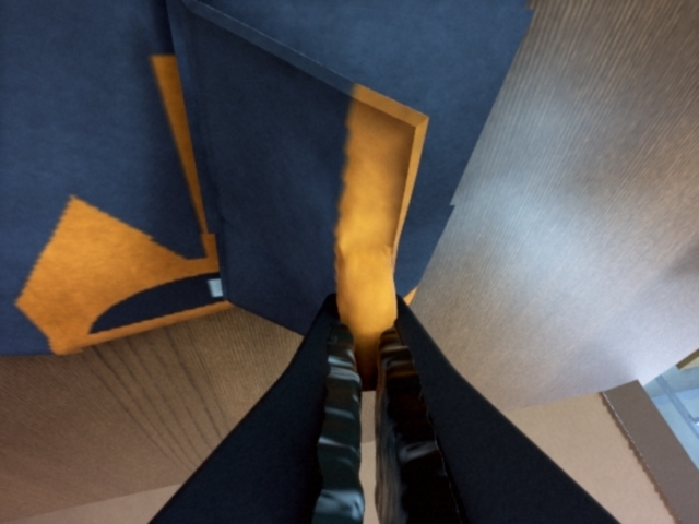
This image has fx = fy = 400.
1. I'd like to know which is nearer the camera: pixel (587, 322) or pixel (248, 259). Return JSON.
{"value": "pixel (248, 259)"}
2. Need depth of pixel (16, 438) from the camera. Measure in centimetres. Return JSON.
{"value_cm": 26.1}
3. Estimate depth: pixel (596, 197). Measure in centimetres. Return JSON.
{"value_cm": 18.6}
4. Depth reading at pixel (191, 177), in centimetres? Return JSON.
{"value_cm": 13.1}
5. How far from the camera would you say pixel (73, 509) is, in centimetres? Return JSON.
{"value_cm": 40.0}
6. What distance is pixel (421, 99) from the camera at, in centimetres? Return JSON.
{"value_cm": 12.0}
